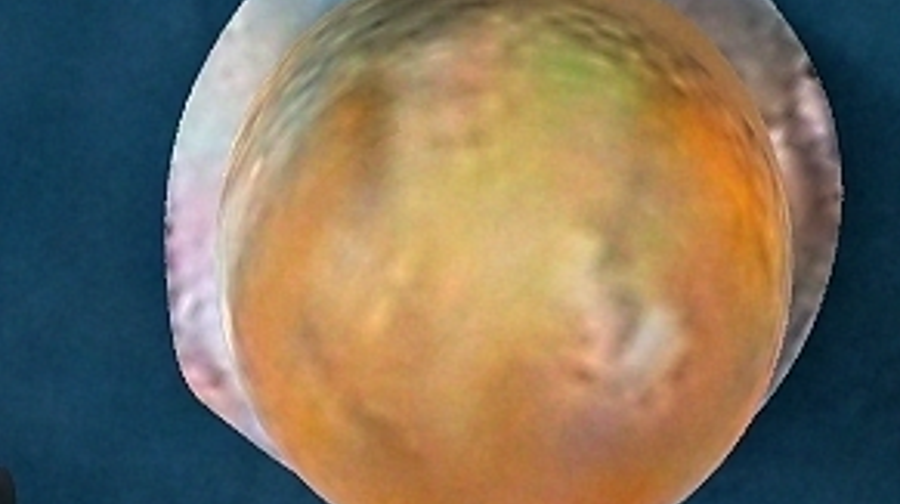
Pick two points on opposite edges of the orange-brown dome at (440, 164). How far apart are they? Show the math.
Physical span ≈ 8.4 cm
Opposite edges: (235, 13), (763, 402)
Span in the image = √((763 - 235)² + (402 - 13)²) = 656 px
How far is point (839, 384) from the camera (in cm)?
24.2
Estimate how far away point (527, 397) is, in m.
0.19
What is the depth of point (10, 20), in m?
0.22
